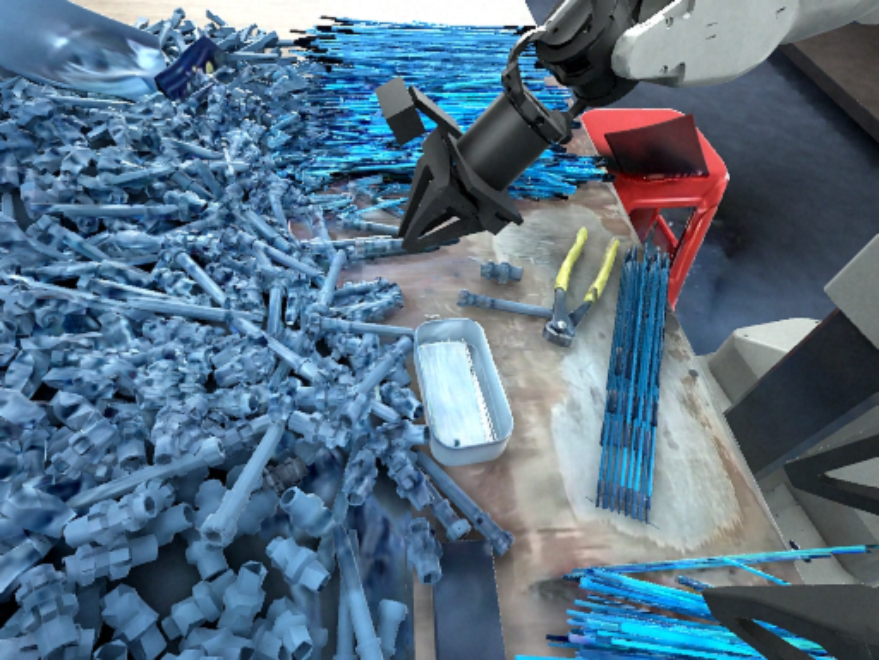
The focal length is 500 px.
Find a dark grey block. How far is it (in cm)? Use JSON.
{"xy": [464, 564], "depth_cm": 33.5}
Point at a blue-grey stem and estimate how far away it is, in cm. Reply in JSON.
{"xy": [385, 244], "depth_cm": 45.9}
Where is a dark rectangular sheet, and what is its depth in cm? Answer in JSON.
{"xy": [665, 148], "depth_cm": 119.1}
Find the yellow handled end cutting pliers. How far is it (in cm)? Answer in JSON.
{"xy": [560, 330], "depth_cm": 47.2}
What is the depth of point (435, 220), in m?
0.465
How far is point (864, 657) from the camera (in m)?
0.146
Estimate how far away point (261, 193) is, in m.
0.537
